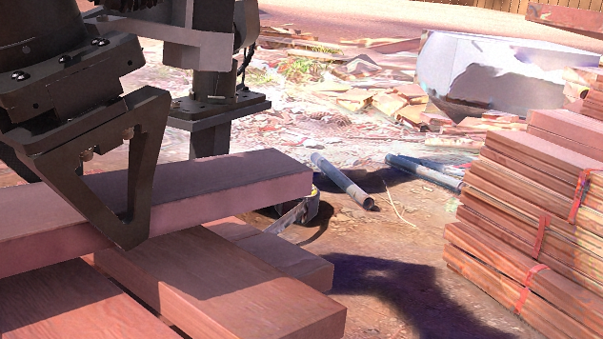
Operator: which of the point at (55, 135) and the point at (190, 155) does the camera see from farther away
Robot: point at (190, 155)
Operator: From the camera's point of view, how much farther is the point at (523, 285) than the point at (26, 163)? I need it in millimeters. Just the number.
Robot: 463
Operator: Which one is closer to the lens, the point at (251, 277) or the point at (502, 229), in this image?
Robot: point at (251, 277)
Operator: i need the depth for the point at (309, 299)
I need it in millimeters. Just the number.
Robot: 335
